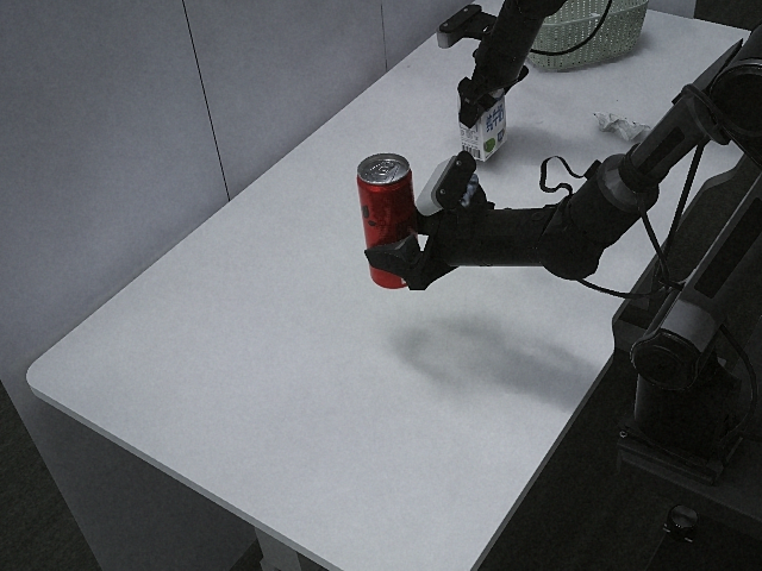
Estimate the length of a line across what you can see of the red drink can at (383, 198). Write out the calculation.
Actual size ≈ 5.6 cm
Edge pixels: (359, 202), (414, 195)
Apparent size = sqrt((414 - 359)^2 + (202 - 195)^2) = 55 px
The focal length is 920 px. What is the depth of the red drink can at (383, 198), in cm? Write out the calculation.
Depth = focal length * actual size / apparent size = 920 * 5.6 / 55 = 93.7 cm
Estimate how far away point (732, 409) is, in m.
0.905
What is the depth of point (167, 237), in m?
1.251
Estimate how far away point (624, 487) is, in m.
1.812
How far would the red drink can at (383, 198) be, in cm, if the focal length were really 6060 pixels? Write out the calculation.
Depth = focal length * actual size / apparent size = 6060 * 5.6 / 55 = 617.0 cm
